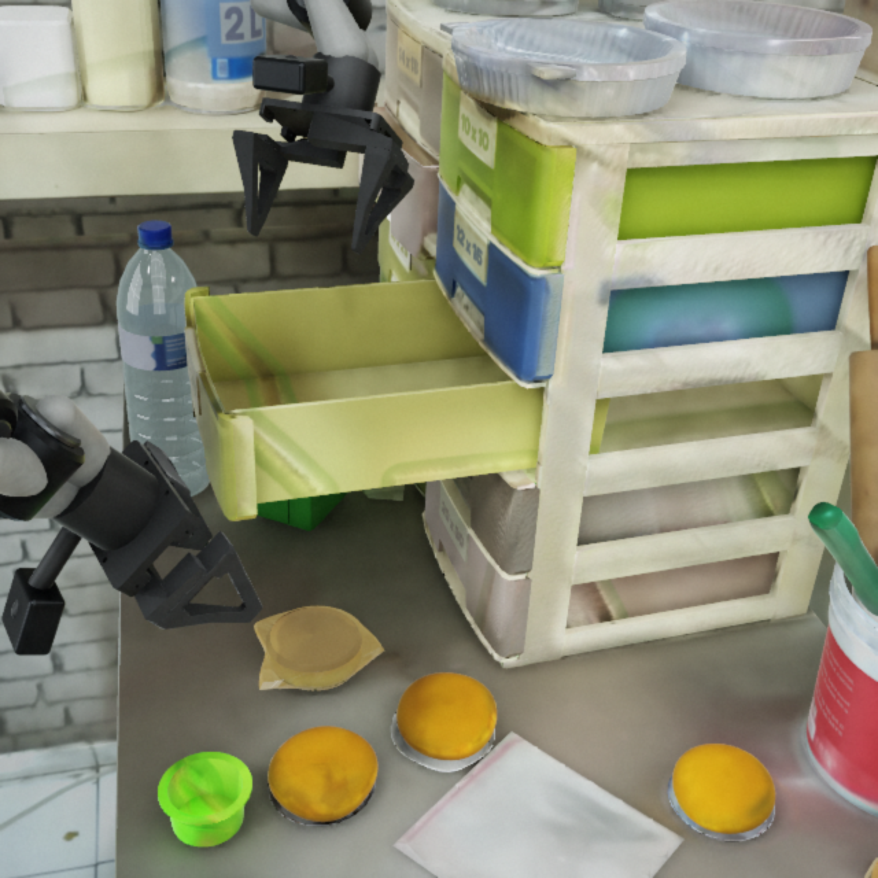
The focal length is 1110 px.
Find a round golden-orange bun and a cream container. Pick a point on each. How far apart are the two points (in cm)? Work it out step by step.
Round golden-orange bun: at (325, 782), depth ≈ 85.9 cm
Cream container: at (109, 66), depth ≈ 124.5 cm
Difference across the image ≈ 73.8 cm
Depth difference = 124.5 − 85.9 = 38.6 cm
Straight-line distance = √(difference across the image² + depth difference²) = √(73.8² + 38.6²) = 83.3 cm
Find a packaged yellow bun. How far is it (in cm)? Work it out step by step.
Position in the image: (309, 652)
Edges: (264, 652), (379, 642)
Size in the image = √((379 − 264)² + (652 − 642)²) = 115 px
True size ≈ 10.2 cm
Distance from the camera = focal length × true size / size in the image = 1110 × 10.2 / 115 = 98.5 cm
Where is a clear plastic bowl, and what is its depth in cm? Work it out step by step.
Position in the image: (542, 84)
Edges: (457, 67), (682, 67)
Size in the image = 682 − 457 = 225 px
True size ≈ 16.2 cm
Distance from the camera = focal length × true size / size in the image = 1110 × 16.2 / 225 = 79.9 cm
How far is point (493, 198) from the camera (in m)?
0.87
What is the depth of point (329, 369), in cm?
107.8
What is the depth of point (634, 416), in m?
1.04
